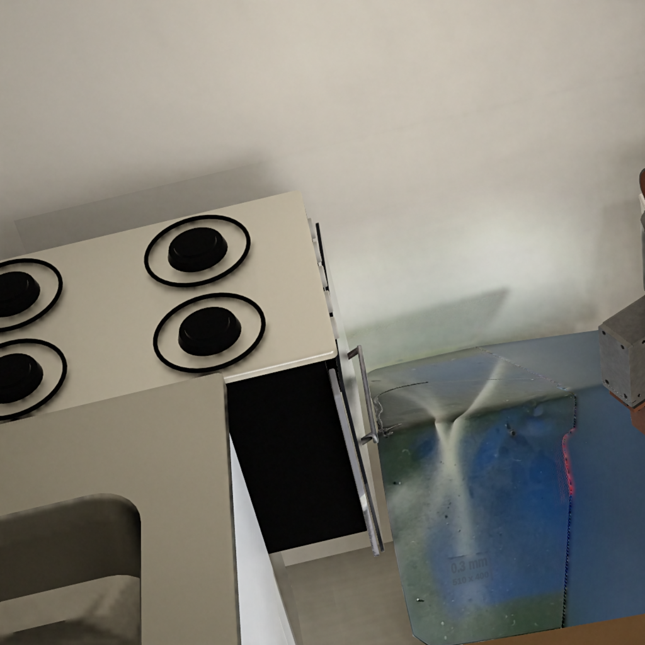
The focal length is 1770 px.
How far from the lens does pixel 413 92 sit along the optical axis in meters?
2.422

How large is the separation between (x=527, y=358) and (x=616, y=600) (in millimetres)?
447

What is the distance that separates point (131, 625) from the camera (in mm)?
2036

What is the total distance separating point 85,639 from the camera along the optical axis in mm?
2033

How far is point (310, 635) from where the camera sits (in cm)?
288.4

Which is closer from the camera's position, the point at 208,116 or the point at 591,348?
the point at 208,116

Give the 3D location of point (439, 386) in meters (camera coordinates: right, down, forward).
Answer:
(0.169, 0.092, 2.565)

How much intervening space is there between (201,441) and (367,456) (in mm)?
460

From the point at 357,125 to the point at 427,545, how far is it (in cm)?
58.1

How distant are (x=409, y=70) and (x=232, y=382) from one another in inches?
21.48

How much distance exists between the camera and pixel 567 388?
2.450 meters

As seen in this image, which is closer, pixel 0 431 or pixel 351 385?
pixel 0 431

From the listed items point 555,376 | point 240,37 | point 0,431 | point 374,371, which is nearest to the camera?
point 0,431

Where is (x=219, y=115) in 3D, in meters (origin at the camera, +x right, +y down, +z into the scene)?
(-0.139, -0.280, 2.402)

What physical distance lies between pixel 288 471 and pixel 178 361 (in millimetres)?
239

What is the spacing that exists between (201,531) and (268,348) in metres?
0.301

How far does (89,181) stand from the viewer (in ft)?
8.006

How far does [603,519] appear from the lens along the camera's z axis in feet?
7.735

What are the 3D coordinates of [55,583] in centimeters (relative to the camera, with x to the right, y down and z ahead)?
(-31.0, 30.3, 206.0)

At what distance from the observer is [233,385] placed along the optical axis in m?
2.178

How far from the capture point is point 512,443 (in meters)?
2.403

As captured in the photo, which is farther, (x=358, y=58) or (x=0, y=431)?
(x=358, y=58)

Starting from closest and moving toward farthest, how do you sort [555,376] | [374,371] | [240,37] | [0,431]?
[0,431] < [240,37] < [555,376] < [374,371]
